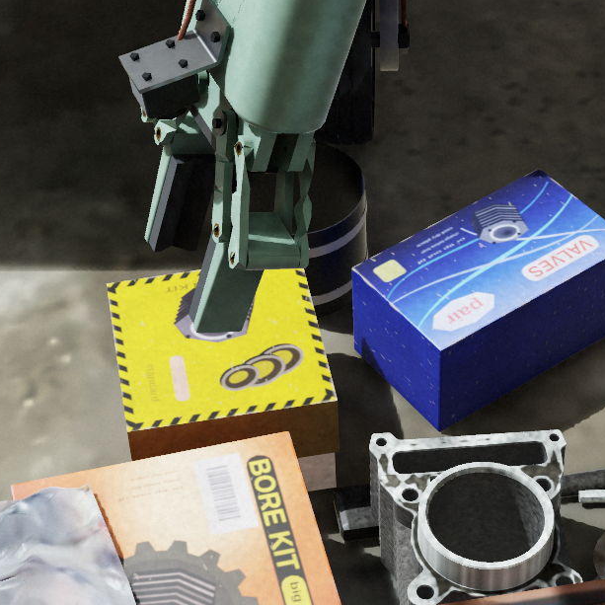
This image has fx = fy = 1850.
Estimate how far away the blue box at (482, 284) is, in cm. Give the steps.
True size ~ 11.4 cm
Opposite edges: (444, 218), (536, 377)
Size in the image = sqrt((536 - 444)**2 + (377 - 218)**2) = 184 px
Depth = focal length * true size / size in the image = 1850 * 11.4 / 184 = 114.6 cm
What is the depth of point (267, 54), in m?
0.73
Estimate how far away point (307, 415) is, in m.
1.06
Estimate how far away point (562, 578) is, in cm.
96.6
